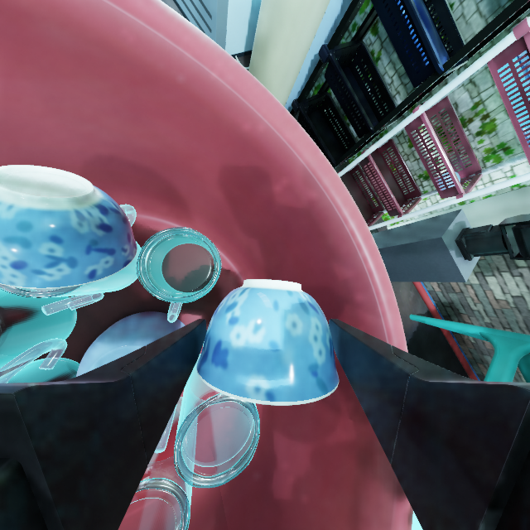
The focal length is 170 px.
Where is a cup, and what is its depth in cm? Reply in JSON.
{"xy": [166, 269], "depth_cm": 13.0}
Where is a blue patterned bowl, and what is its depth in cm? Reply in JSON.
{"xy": [286, 366], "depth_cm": 6.7}
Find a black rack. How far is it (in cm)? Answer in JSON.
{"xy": [358, 103], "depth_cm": 78.6}
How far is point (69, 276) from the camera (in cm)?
10.3
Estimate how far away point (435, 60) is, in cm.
57.0
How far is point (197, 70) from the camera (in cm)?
8.0
